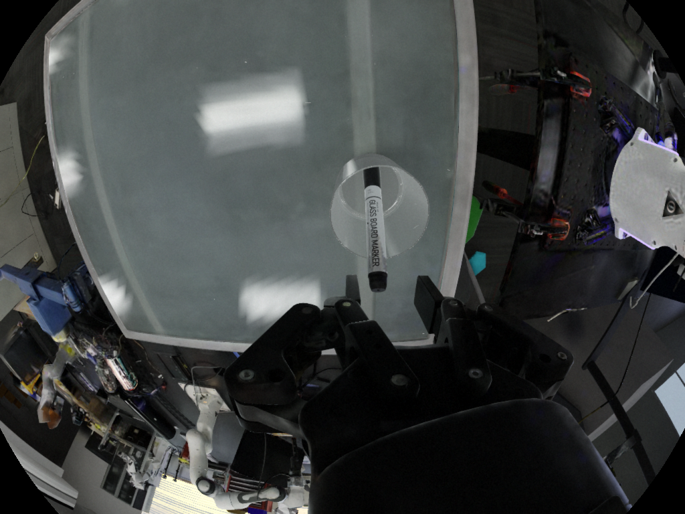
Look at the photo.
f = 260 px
the spot at pixel [315, 388] range from camera (millimetres):
1332
viewer distance to the marker located at [377, 225] (millimetres):
219
camera depth of the spot at pixel [630, 181] (millimetres):
192
